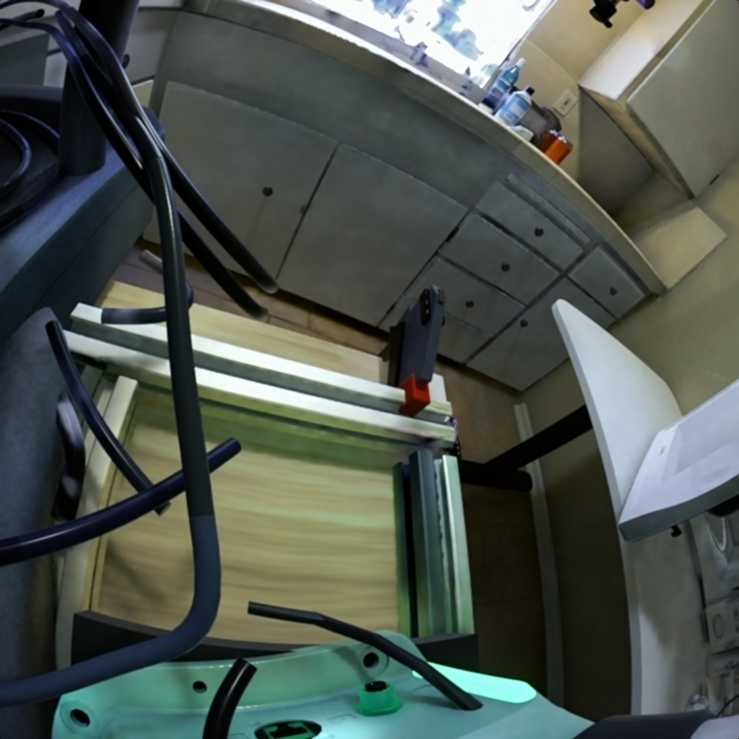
Identify the one closer to the camera: the bottle at (x=494, y=100) or the surface at (x=244, y=265). surface at (x=244, y=265)
Give me the range from the camera to the surface at (x=472, y=154). (Unit: inches) Just the number. 34.1
depth of the surface at (x=571, y=260)
(Unit: inches) Just the number. 43.0
Figure out the depth difference between the surface at (x=492, y=343) and the closer surface at (x=530, y=115)
(Unit: inches) Just the number. 19.1
From where this photo was taken, how far away is the surface at (x=218, y=425), in inches? Just the number. 9.1
Camera-to-surface at (x=320, y=412) range, in inches? Just the number. 9.1
Judging from the image, how far is the surface at (x=571, y=260) from the bottle at (x=494, y=100), in inches? Just the number. 24.0
How distant is the surface at (x=320, y=412) from the surface at (x=492, y=343), in inches? Just the number. 53.3
